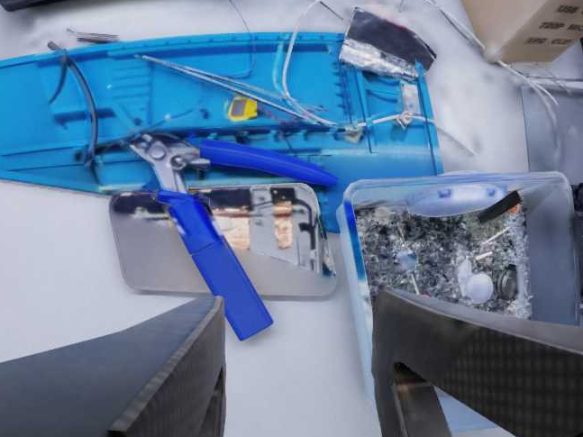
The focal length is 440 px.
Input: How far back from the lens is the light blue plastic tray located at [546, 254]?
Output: 27.4 cm
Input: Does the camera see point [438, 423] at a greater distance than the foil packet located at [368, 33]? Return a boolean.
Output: False
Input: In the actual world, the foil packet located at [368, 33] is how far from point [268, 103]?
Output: 9.2 cm
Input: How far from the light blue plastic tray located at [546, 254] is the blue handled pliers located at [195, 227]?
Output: 23.6 cm
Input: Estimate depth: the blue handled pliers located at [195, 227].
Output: 25.9 cm
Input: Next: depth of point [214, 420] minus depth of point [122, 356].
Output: 2.9 cm
